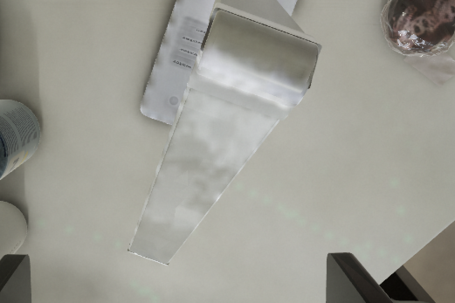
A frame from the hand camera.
* **the wrapped snack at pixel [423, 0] depth estimate (mm):** 502
* **Image up/down needed from the gripper axis for the wrapped snack:** up
* **approach-axis distance from the fingertips to the spot at pixel [189, 91] (mm):** 24
* **in-plane offset from the tool axis to the spot at pixel [189, 91] (mm):** right 3, then up 53
* **required lateral move for the wrapped snack:** right
